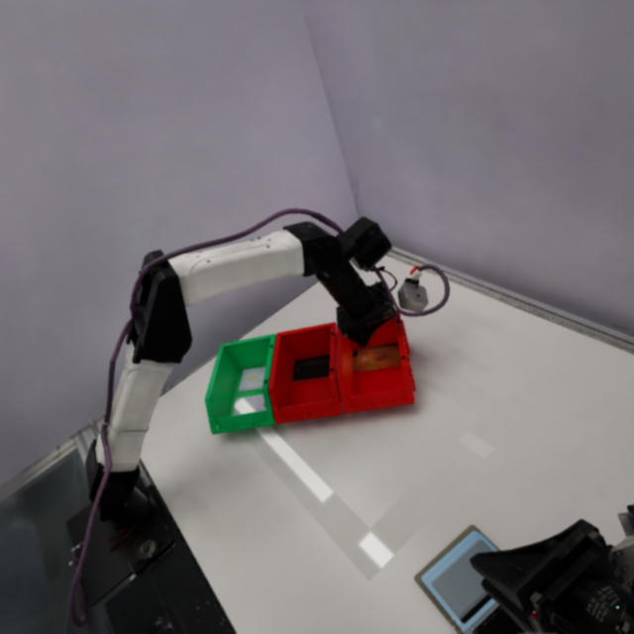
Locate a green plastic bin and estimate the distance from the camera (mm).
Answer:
(222, 373), 899 mm

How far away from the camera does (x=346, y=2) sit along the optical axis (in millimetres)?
838

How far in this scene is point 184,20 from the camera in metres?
0.82

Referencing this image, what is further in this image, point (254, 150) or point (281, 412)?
point (254, 150)

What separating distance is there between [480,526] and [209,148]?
813 millimetres

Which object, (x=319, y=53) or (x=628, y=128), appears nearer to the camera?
(x=628, y=128)

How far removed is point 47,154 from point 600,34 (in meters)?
0.81

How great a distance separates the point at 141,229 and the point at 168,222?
0.185ft

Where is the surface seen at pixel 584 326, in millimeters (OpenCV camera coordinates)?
(478, 17, 832)

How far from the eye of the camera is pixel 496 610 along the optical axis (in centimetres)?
53.7

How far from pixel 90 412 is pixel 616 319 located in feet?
3.36

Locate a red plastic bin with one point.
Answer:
(298, 394)

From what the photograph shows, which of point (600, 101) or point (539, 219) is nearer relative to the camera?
point (600, 101)

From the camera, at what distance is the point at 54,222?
81.4cm

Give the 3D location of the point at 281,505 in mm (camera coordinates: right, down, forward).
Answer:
(-54, 292, 723)

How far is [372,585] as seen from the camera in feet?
1.97

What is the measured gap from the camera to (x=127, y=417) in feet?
2.17

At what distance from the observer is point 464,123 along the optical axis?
0.79m

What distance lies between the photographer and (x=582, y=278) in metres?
0.79
